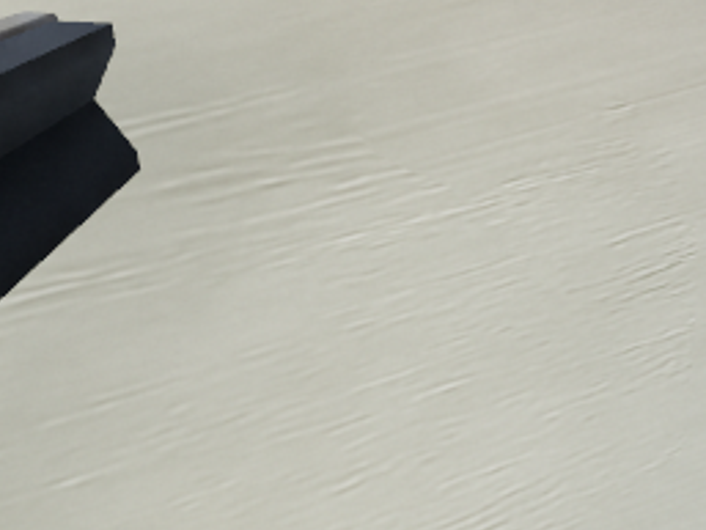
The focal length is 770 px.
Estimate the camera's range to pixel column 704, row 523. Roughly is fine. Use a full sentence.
The camera's distance to pixel column 704, row 523 comes out to 0.32 metres.
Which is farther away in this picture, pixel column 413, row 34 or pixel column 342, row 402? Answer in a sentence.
Between pixel column 413, row 34 and pixel column 342, row 402, the object deeper in the scene is pixel column 413, row 34.
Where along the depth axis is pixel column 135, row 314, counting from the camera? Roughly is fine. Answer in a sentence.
Along the camera's viewing axis, pixel column 135, row 314 is 0.37 metres out.
